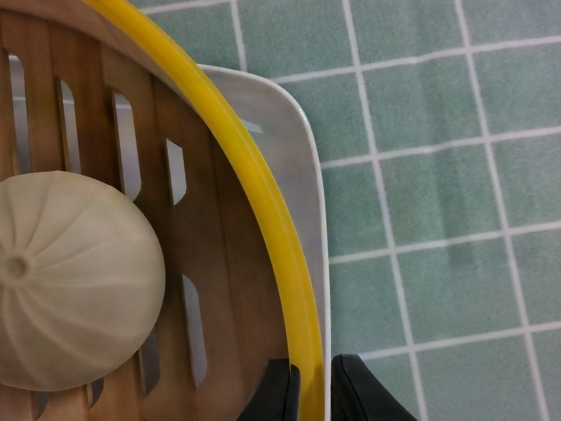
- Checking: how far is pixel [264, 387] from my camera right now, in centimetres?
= 9.4
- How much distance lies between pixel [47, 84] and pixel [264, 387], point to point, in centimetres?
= 11.0
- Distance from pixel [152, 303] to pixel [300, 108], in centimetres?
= 9.9
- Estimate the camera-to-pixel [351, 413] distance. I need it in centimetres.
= 8.5
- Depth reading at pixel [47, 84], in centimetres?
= 15.5
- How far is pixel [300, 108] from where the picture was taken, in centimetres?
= 19.6
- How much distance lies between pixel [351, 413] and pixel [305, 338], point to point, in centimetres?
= 2.3
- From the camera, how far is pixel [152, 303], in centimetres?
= 12.5
